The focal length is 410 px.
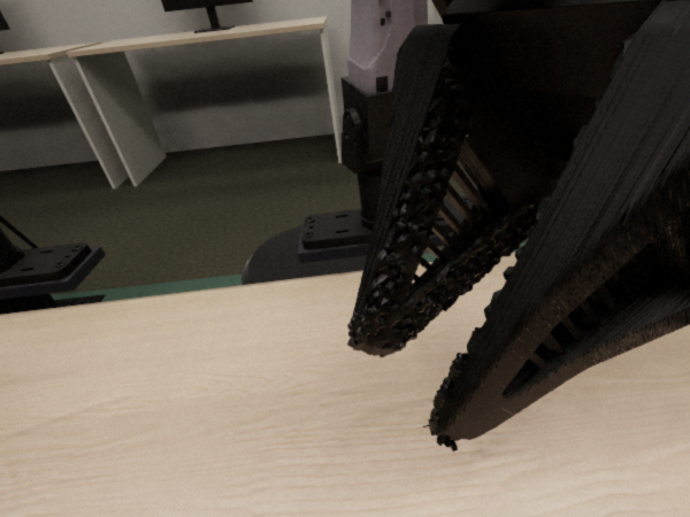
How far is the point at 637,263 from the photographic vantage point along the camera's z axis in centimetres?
7.9

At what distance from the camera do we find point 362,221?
46.2 centimetres

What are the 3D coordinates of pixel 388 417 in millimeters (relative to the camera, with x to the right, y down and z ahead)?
(29, 106, 248)

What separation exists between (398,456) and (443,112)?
19.6cm

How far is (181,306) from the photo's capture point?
0.400 meters

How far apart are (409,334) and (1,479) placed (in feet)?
0.971

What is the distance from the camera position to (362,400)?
0.867 feet

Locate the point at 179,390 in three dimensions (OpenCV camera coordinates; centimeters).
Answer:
(-12.0, 10.2, 30.0)

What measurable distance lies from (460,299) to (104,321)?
1.084 ft

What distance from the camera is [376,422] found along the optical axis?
0.808 feet

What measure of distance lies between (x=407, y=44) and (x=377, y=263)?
5.2 cm

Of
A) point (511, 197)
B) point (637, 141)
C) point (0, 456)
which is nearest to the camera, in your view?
point (637, 141)

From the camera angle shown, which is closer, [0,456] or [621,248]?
[621,248]

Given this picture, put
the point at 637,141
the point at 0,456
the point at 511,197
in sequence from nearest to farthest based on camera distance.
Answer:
the point at 637,141
the point at 511,197
the point at 0,456

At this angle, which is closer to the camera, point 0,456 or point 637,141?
point 637,141

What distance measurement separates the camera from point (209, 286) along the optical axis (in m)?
1.717

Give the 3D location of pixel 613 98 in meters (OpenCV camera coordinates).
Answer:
(0.040, -0.023, 0.062)

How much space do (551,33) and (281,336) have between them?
0.293 metres

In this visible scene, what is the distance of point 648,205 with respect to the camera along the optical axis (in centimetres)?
5.6

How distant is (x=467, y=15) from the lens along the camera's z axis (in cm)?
9.5

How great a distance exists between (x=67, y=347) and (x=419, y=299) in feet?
1.219

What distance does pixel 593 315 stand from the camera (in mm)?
81

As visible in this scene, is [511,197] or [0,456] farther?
[0,456]
